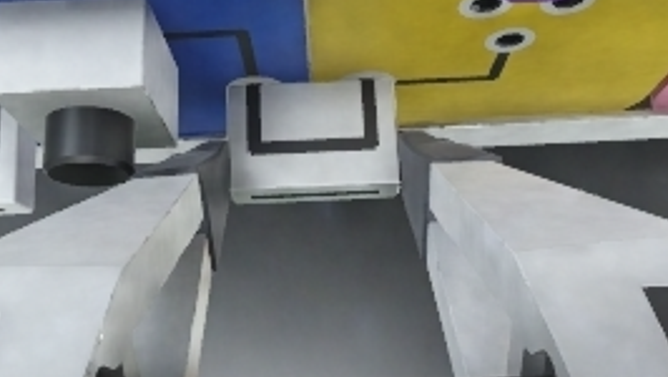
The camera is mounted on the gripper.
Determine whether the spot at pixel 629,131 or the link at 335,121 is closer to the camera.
link at 335,121
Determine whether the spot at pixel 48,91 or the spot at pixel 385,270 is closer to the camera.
spot at pixel 48,91
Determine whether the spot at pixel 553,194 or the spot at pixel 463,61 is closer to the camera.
spot at pixel 553,194
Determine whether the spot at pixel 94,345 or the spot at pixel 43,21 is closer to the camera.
spot at pixel 94,345
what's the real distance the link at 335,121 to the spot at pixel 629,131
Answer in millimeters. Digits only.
82
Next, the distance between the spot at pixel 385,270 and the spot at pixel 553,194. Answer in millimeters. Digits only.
132
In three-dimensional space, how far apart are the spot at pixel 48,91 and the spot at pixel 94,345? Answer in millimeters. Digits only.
59
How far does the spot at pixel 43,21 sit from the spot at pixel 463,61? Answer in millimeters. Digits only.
83
